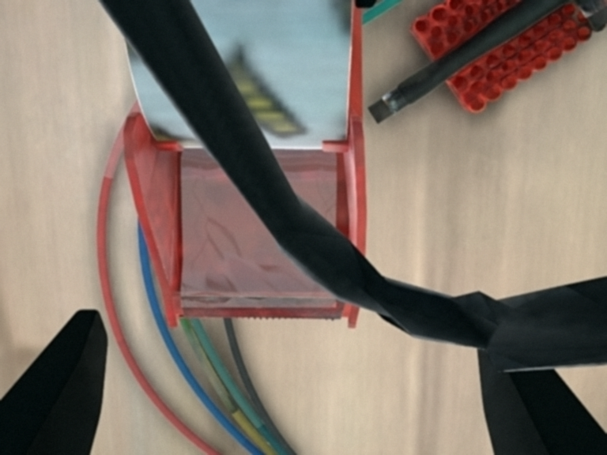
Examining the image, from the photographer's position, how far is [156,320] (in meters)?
0.315

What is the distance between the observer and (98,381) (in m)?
0.128

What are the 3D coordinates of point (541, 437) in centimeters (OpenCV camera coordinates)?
(3.9, 3.4, 10.3)

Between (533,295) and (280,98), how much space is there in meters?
0.119

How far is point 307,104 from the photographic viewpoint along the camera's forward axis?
0.490 feet

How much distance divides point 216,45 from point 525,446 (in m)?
0.100

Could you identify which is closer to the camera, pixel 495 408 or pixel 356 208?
pixel 495 408

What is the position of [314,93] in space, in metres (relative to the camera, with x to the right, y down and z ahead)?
(0.003, -0.031, 0.146)

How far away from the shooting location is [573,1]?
26.6cm

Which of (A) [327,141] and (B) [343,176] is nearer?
(A) [327,141]

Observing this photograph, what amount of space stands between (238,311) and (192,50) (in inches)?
6.23

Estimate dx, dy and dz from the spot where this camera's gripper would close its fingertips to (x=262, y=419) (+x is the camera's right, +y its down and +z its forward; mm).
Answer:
(-19, 77, 192)

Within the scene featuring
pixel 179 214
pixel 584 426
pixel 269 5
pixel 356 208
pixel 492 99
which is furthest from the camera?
pixel 492 99

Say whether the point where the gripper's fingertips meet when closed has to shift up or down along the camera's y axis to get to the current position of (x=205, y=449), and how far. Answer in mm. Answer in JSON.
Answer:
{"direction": "down", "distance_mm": 94}

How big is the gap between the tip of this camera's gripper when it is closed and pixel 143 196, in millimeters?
54

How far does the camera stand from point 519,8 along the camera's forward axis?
10.38 inches

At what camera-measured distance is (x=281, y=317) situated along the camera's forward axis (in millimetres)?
189

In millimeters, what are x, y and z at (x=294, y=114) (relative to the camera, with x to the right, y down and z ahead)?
(-2, -27, 152)

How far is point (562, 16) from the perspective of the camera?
27.0 cm

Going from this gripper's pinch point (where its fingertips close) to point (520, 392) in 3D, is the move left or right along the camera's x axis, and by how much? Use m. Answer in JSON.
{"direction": "right", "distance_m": 0.040}

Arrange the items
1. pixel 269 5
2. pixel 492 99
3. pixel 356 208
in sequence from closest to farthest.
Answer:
pixel 269 5, pixel 356 208, pixel 492 99

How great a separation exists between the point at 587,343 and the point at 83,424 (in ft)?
0.366

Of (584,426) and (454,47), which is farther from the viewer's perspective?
(454,47)

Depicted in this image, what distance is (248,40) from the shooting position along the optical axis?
137 millimetres

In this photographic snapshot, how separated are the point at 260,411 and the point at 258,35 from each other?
0.765ft

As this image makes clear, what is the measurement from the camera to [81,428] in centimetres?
12.1
